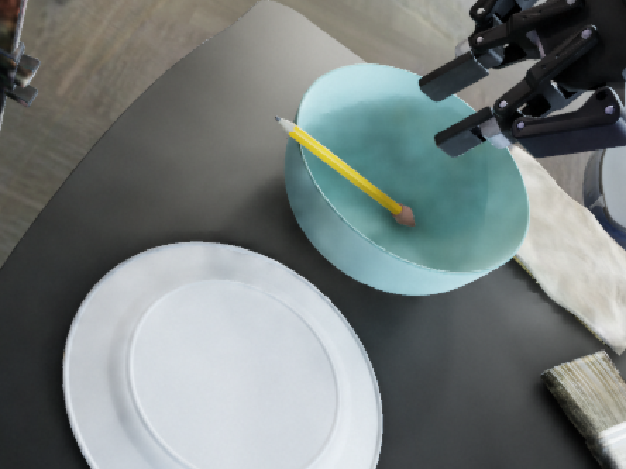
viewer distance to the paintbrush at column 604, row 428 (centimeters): 59.9
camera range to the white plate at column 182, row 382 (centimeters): 48.4
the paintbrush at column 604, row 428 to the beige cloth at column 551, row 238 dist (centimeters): 16.2
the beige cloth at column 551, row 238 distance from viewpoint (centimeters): 70.2
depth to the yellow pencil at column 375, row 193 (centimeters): 60.2
